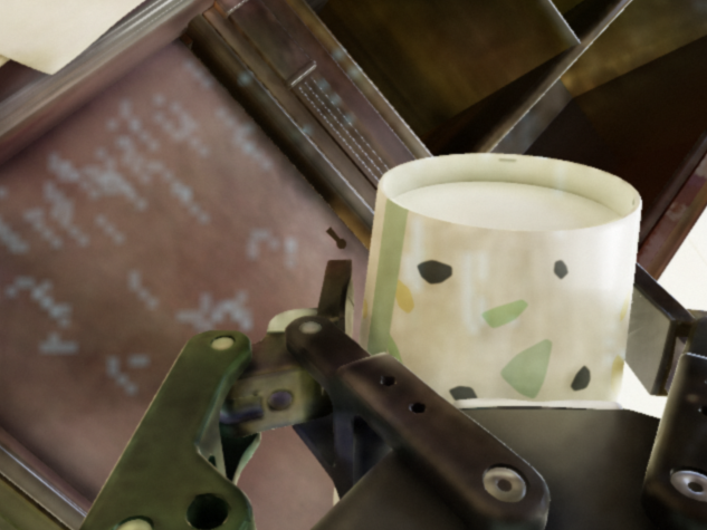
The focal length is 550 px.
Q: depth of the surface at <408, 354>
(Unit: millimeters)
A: 126 millimeters
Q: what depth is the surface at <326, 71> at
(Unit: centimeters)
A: 24.3 centimeters
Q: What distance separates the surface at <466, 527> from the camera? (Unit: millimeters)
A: 75 millimeters
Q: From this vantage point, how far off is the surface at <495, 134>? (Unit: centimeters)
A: 27.2 centimeters
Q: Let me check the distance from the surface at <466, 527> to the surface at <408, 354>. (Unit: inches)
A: 2.1 inches
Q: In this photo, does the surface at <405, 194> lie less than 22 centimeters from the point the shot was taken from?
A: yes
